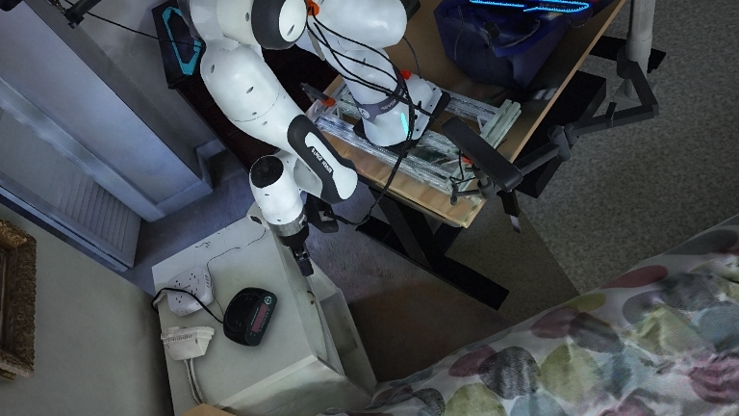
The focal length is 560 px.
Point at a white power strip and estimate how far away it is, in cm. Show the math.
Location: (191, 277)
Endpoints: (189, 292), (202, 267)
Size in pixels = sqrt((202 - 189)^2 + (292 - 267)^2) = 28 px
True size ≈ 7.1 cm
Depth = focal length * true size / size in pixels = 560 * 7.1 / 28 = 142.0 cm
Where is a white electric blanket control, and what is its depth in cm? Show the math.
Location: (193, 344)
Endpoints: (163, 343), (208, 343)
Size in pixels = 208 - 163 = 45 px
True size ≈ 10.7 cm
Depth = focal length * true size / size in pixels = 560 * 10.7 / 45 = 133.2 cm
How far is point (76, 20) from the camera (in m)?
1.275
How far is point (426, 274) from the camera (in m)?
2.042
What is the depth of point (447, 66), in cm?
154.5
